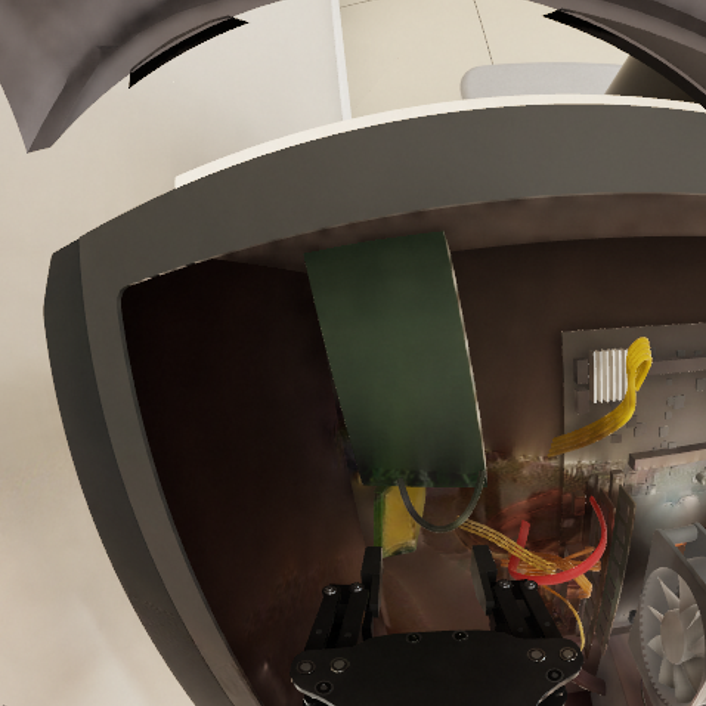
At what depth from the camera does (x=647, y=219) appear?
14.1 centimetres

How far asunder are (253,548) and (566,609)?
217 millimetres

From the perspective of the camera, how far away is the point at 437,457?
169 mm

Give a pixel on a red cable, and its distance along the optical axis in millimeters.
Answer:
(516, 560), 203 millimeters

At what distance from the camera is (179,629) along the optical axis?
0.330 ft

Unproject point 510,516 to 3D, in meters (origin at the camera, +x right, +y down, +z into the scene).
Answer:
(0.103, 0.108, 0.234)

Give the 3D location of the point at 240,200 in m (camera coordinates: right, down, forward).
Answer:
(-0.023, -0.031, 0.075)

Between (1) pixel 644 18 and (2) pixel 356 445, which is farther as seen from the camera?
(2) pixel 356 445

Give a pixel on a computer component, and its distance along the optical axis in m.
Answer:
(624, 545), 0.180 m

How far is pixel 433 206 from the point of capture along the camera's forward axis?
6.5 cm

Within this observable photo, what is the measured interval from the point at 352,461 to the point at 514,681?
188mm

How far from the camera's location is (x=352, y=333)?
17.3 cm

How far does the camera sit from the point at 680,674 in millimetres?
110

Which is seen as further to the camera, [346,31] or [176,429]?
[346,31]

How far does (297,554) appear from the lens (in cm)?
17.4

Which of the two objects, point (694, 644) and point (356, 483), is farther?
point (356, 483)

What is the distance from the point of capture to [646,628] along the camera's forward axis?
0.525 ft

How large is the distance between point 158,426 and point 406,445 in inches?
4.15

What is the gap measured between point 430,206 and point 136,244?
67 mm
